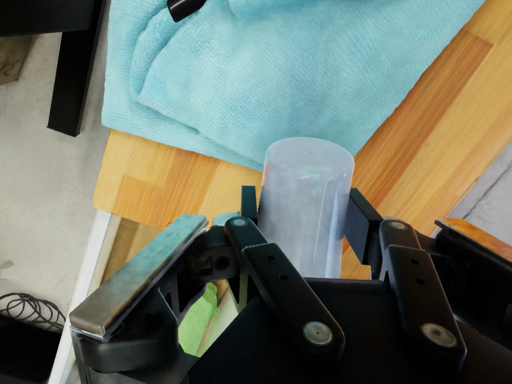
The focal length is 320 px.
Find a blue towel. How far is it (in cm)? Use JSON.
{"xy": [346, 38], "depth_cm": 17.9}
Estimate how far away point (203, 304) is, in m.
0.36
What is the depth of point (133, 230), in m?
0.35
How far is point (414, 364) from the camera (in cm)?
6.9
